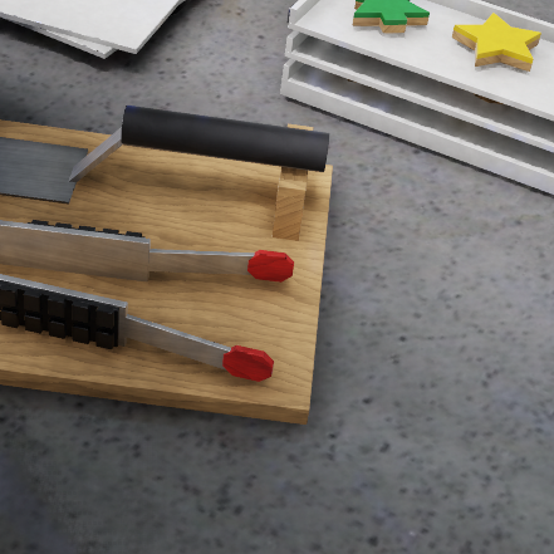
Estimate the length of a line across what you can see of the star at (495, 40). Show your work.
True size ~ 3.7 cm
Endpoints: (452, 36), (537, 44)
Size in pixels = sqrt((537 - 452)**2 + (44 - 36)**2) = 85 px
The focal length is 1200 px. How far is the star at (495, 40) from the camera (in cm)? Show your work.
Depth = focal length * true size / size in pixels = 1200 * 3.7 / 85 = 52.2 cm
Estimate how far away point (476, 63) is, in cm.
49.1
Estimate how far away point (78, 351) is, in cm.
38.8
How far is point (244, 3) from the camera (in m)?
0.591
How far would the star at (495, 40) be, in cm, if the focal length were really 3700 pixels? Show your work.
Depth = focal length * true size / size in pixels = 3700 * 3.7 / 85 = 161.1 cm
